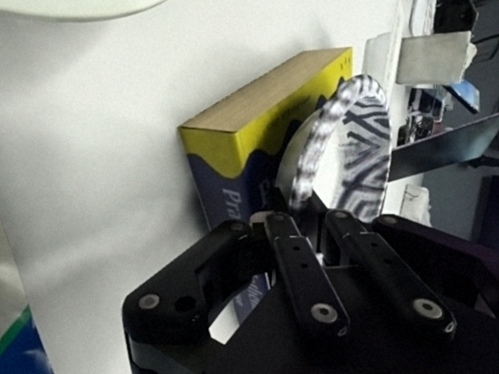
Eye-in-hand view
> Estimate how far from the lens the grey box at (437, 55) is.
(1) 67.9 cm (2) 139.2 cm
(1)
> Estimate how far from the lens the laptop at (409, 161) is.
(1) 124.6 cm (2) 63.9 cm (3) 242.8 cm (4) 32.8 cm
(2)
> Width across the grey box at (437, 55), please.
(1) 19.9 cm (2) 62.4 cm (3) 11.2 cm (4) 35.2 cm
(3)
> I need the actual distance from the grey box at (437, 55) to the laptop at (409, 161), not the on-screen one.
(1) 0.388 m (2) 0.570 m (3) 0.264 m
(3)
